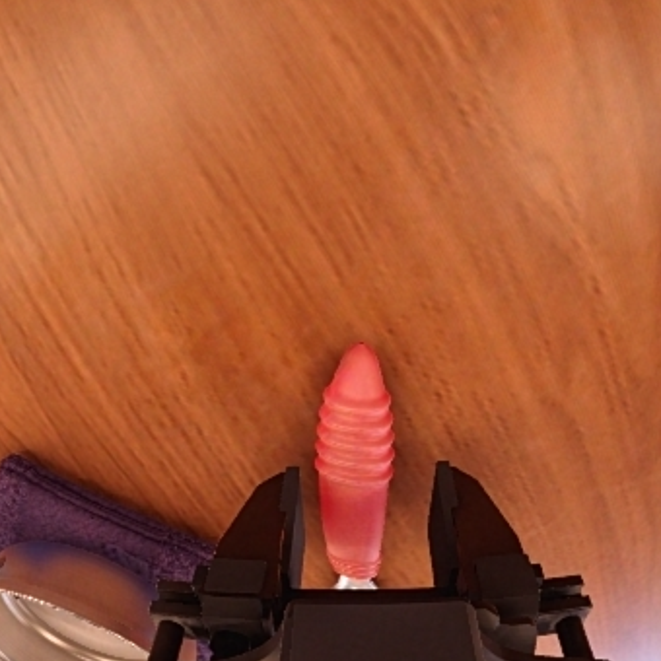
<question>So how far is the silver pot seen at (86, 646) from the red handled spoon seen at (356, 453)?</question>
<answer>166 millimetres</answer>
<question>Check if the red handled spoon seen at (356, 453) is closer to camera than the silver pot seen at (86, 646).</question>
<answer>yes</answer>
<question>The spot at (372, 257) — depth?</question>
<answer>121 millimetres</answer>
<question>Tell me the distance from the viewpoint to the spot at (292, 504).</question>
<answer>119 millimetres</answer>
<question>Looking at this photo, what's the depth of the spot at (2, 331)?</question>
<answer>132 millimetres</answer>
